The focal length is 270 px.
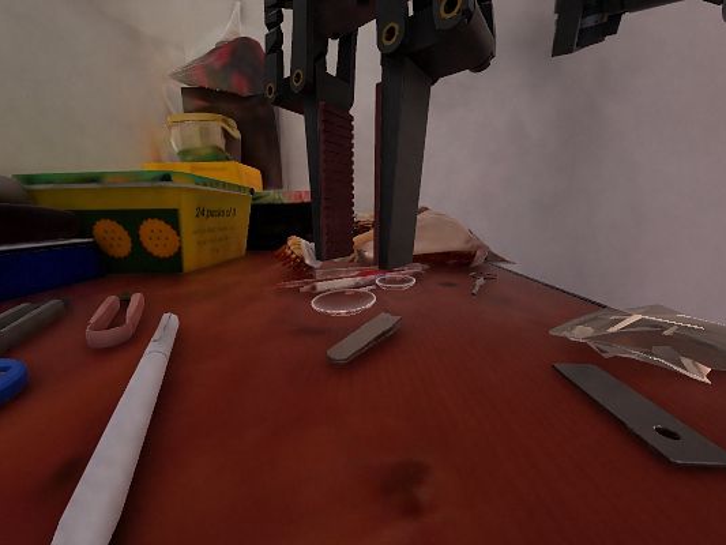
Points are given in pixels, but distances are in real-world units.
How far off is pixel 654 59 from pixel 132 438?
40.62 inches

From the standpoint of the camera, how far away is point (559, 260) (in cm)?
72.8

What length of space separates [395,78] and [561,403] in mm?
129

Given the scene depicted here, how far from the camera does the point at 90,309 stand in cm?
18.7

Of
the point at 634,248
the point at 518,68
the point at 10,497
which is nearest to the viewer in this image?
the point at 10,497

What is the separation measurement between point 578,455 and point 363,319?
11.5 cm

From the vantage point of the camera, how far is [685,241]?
727mm

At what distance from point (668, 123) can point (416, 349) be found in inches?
36.59

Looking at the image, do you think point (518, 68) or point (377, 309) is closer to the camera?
point (377, 309)

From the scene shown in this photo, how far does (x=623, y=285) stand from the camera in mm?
747

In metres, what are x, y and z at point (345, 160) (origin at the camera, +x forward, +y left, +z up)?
(0.133, 0.010, 0.055)

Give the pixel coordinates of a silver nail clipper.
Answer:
(388, 327)

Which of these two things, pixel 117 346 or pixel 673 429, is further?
pixel 117 346

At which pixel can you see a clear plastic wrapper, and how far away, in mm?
(649, 331), 124 mm

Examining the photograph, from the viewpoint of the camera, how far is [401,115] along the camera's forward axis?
3.84 inches

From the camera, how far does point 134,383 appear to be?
8.9cm

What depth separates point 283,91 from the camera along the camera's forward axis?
5.01 inches

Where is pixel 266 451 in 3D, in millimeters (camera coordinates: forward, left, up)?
(77, 28, -52)

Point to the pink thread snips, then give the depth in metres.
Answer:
(112, 337), 0.132 metres

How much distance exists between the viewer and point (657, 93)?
65.1cm
